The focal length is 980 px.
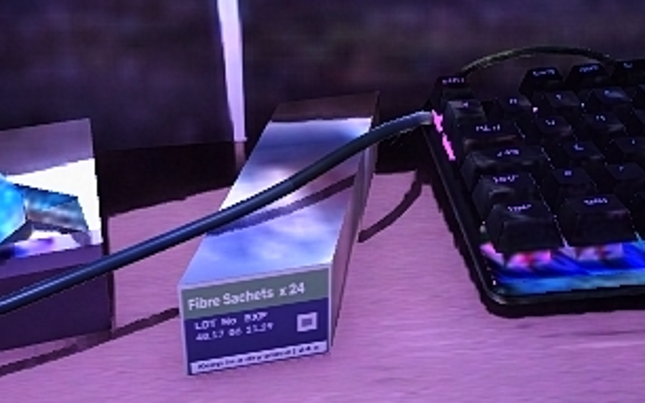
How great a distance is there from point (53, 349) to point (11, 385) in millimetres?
21

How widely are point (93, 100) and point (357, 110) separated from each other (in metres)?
0.140

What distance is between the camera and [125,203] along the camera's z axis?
415 millimetres

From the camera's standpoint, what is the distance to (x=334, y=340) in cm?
31.3

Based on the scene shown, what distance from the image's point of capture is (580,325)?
31.8cm

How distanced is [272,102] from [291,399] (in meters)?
0.231

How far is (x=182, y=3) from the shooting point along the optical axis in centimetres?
46.2

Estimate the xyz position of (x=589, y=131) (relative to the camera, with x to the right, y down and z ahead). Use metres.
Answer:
(0.100, -0.026, 0.373)

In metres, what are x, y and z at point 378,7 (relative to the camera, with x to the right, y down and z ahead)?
(0.027, -0.094, 0.476)

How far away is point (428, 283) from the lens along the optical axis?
1.132 ft

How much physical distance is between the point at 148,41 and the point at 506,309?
0.756ft

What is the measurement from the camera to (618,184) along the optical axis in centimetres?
33.8

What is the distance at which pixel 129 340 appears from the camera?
315 millimetres

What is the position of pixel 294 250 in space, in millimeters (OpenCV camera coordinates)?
(-9, 15, 301)

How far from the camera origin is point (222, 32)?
470 millimetres

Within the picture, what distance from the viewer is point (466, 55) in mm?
491
